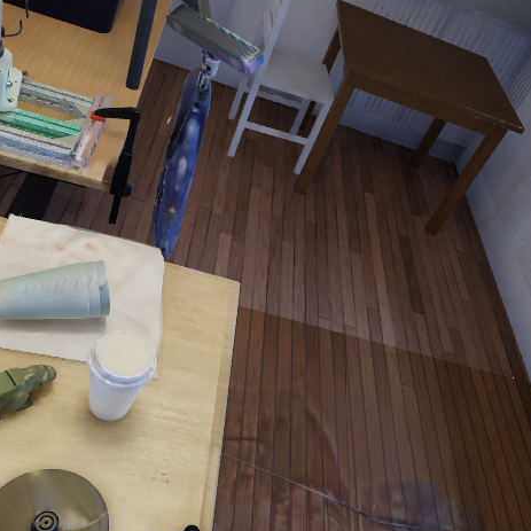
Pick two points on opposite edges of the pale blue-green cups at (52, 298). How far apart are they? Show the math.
Physical span ≈ 7.4 cm
Edge pixels: (49, 269), (54, 318)
Span in pixels = sqrt((54 - 49)^2 + (318 - 269)^2) = 49 px
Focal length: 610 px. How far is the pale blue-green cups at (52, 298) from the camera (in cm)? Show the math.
Depth = focal length * physical span / span in pixels = 610 * 7.4 / 49 = 92.1 cm
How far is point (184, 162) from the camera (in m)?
1.199
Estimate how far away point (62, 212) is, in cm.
240.5
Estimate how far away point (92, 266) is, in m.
0.929
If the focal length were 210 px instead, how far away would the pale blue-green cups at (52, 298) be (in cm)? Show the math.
Depth = focal length * physical span / span in pixels = 210 * 7.4 / 49 = 31.7 cm
